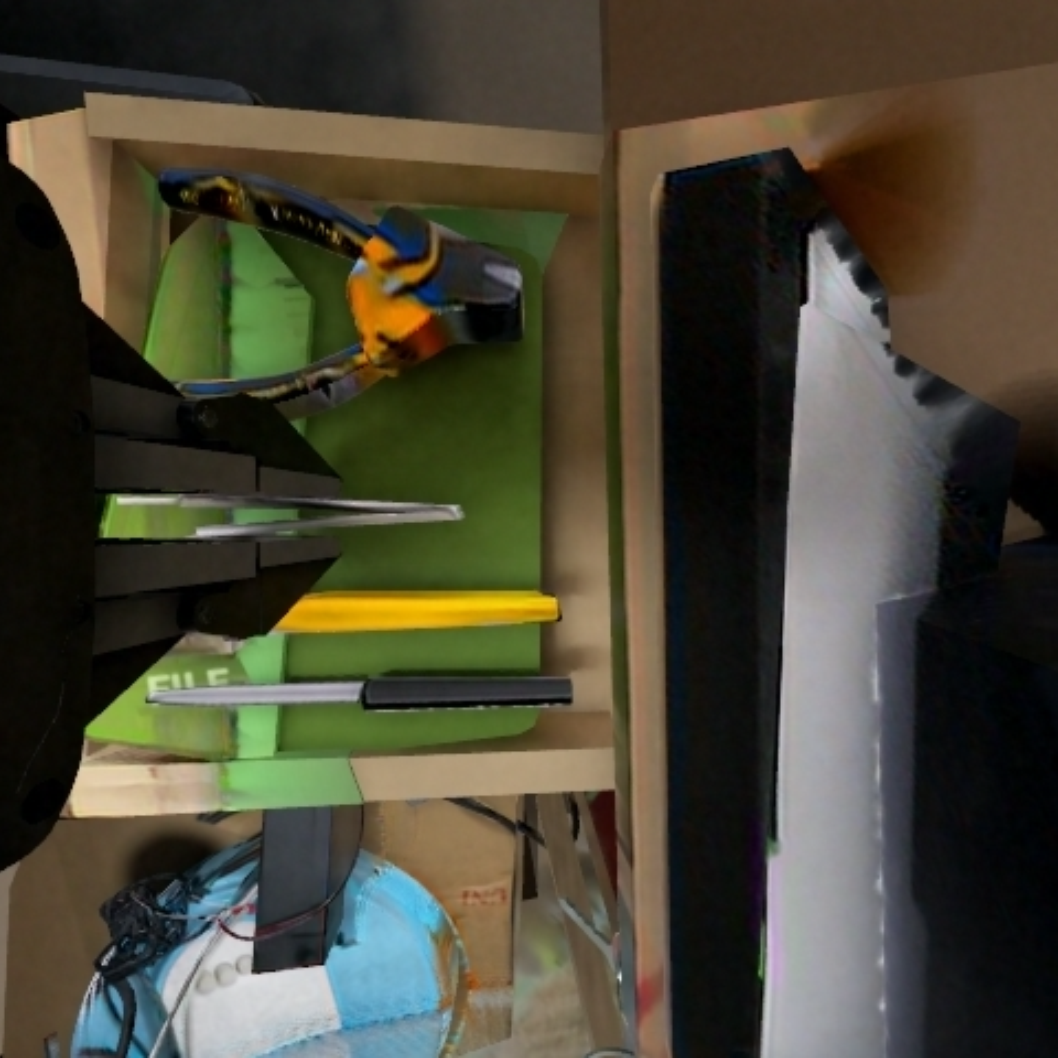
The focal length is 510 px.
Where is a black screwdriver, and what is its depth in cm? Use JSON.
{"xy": [325, 693], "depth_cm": 17.4}
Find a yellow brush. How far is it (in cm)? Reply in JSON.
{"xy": [380, 609], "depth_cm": 16.6}
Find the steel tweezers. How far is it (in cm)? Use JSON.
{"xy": [241, 530], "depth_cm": 15.0}
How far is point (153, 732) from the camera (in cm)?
17.2
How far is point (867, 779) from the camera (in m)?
0.121
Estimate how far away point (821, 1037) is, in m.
0.128
